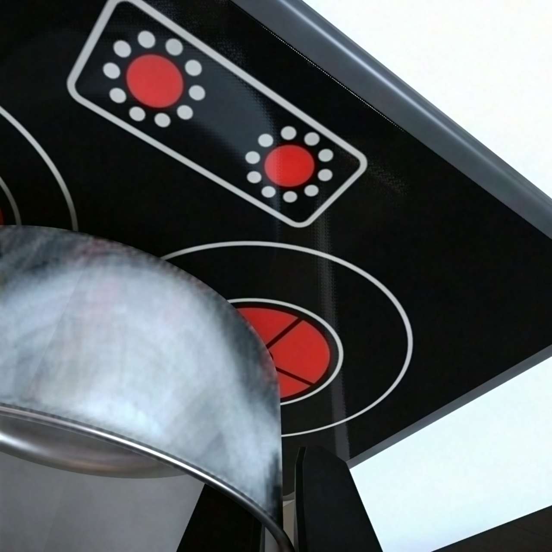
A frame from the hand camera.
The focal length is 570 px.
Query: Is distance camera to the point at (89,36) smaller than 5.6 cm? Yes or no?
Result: No
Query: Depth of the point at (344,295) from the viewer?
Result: 17.3 cm
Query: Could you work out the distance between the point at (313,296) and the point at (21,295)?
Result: 9.1 cm
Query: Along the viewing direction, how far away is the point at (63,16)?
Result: 11.5 cm
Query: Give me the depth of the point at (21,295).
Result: 10.2 cm
